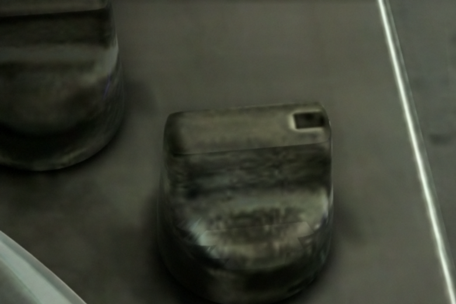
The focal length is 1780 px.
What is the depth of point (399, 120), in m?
0.487
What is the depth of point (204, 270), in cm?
43.6
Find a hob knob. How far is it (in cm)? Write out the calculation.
Location: (235, 250)
Opposite edges: (157, 206), (333, 202)
Apparent size = √((333 − 157)² + (206 − 202)²) = 176 px
Physical size ≈ 4.3 cm
Distance = focal length × physical size / apparent size = 1780 × 4.3 / 176 = 43.5 cm
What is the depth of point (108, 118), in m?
0.468
